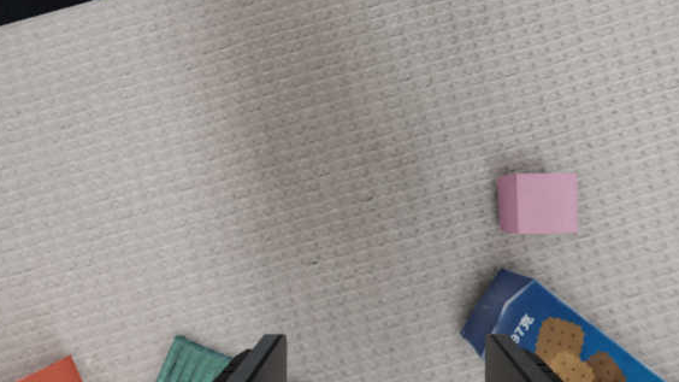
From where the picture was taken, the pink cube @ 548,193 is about 0.190 meters away.
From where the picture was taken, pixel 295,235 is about 0.241 meters away.
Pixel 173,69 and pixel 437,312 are 0.241 meters apart.
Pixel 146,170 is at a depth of 0.254 meters.
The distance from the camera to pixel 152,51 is 0.255 meters.
